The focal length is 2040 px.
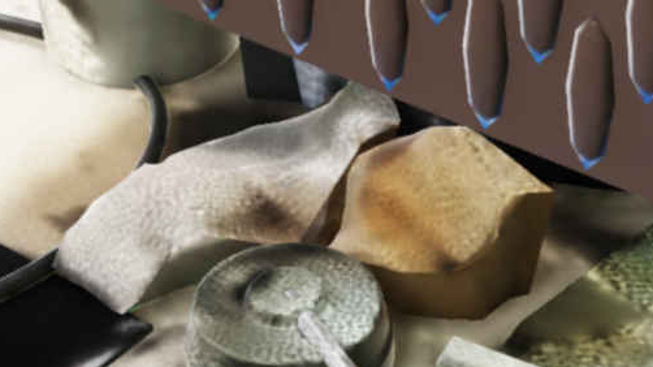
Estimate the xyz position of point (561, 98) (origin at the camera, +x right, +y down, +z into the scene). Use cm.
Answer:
(4.2, -1.5, 36.3)

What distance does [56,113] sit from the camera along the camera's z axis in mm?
917

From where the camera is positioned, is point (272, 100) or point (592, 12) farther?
point (272, 100)

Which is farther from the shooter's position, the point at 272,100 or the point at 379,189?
the point at 272,100

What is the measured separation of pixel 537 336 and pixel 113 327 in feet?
0.541

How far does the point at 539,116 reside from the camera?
369 millimetres

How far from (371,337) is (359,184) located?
0.091m

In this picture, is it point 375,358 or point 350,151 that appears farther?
point 350,151

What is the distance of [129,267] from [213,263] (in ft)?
0.111

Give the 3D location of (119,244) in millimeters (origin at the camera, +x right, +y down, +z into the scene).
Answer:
(-82, 24, 802)

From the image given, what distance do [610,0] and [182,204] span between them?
1.552ft

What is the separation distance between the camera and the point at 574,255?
0.826 m

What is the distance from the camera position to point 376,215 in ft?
2.648

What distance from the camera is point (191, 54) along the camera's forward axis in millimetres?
923

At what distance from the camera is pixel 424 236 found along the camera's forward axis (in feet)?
2.589

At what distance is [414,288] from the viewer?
78.6cm

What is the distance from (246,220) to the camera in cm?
81.1
